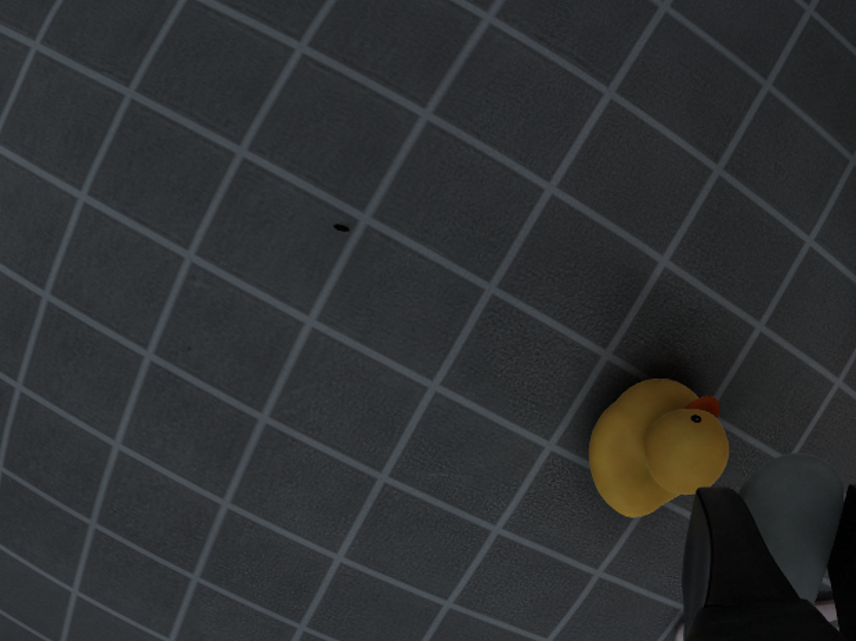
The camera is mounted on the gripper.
(1) Report the distance the yellow rubber duck at (668, 451) lies ahead of the fingertips along the gripper's heading. Report lengths in cm.
Solution: 7.8 cm
(2) Where does the yellow rubber duck at (668, 451) sit laterally compared with the fingertips (cm)?
Solution: left 0.9 cm
